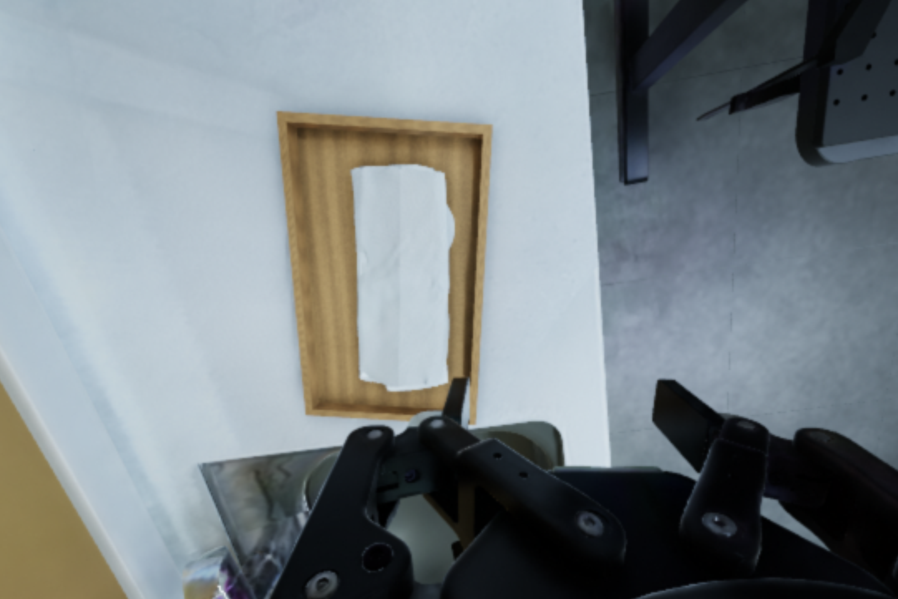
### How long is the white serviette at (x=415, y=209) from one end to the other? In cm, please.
22.0 centimetres

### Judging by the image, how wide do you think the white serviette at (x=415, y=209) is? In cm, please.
9.4 centimetres

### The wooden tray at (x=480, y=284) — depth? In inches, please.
13.6 inches

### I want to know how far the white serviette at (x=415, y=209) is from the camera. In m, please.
0.322 metres

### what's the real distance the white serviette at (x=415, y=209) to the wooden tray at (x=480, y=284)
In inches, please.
3.6 inches

